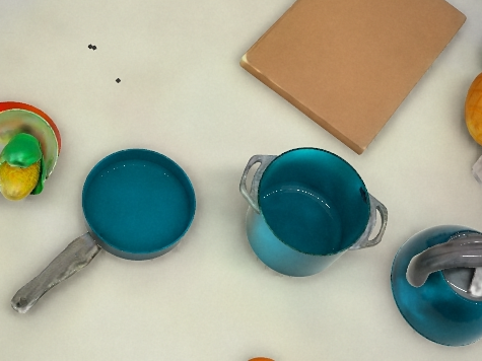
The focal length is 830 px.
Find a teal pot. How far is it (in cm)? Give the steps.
Location: (295, 214)
Endpoints: (245, 221), (376, 199)
Size in pixels = sqrt((376 - 245)**2 + (221 - 199)**2) = 133 px
Actual size ~ 13.3 cm
Depth = focal length * actual size / size in pixels = 830 * 13.3 / 133 = 83.0 cm
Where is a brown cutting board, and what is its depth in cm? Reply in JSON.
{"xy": [363, 43], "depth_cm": 99.3}
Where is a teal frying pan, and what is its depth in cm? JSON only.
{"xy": [158, 215], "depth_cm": 85.4}
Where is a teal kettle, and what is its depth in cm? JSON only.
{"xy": [432, 298], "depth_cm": 82.2}
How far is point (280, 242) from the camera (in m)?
0.786
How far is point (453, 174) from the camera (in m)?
0.955
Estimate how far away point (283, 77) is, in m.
0.947
